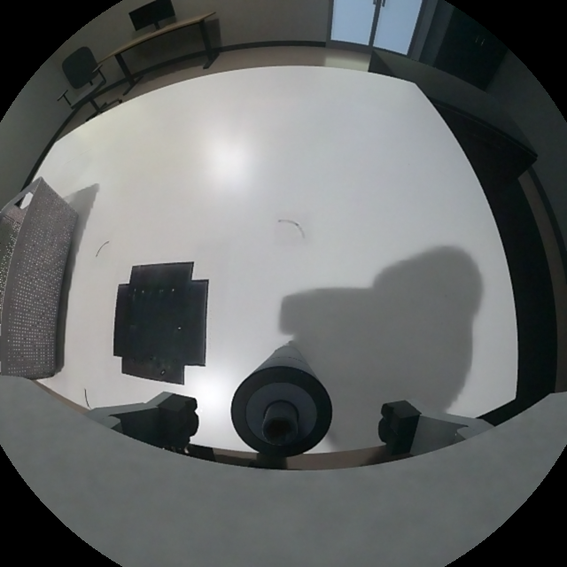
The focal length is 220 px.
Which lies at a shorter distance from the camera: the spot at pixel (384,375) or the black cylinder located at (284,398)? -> black cylinder located at (284,398)
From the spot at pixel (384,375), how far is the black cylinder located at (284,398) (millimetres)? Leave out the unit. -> 205
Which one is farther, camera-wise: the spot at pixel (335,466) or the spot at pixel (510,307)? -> spot at pixel (335,466)
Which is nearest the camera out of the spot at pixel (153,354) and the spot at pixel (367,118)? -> spot at pixel (153,354)
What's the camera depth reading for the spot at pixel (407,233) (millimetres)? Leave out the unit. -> 265
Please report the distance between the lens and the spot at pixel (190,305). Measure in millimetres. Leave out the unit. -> 251
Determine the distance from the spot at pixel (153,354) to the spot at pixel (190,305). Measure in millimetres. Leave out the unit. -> 82
